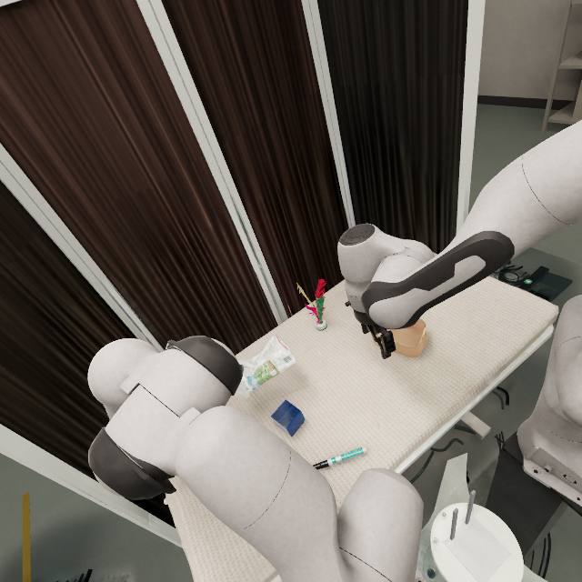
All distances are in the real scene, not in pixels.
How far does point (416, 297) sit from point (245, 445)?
1.099 feet

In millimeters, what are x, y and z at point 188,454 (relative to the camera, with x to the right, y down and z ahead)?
(-108, 173, 377)

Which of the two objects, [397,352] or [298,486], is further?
[397,352]

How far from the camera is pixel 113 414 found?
599 millimetres

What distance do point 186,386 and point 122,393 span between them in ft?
0.35

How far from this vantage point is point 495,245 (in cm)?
46.0

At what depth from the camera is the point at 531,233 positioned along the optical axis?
1.486 feet

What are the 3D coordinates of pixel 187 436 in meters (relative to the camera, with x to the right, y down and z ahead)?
(-0.114, 0.160, 0.394)

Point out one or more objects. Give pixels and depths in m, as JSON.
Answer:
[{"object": "colourful feather shuttlecock", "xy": [319, 296], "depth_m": 1.183}, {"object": "blue box", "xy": [290, 418], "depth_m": 0.966}]

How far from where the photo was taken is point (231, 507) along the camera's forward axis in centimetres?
37.3

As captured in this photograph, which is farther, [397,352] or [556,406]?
[397,352]

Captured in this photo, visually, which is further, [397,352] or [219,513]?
[397,352]

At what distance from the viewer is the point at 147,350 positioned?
512mm

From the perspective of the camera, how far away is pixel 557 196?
16.31 inches

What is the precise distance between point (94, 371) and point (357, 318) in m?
0.52

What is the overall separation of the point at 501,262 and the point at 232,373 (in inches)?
15.18

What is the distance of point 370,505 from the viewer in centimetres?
47.2

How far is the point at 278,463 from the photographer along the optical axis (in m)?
0.40
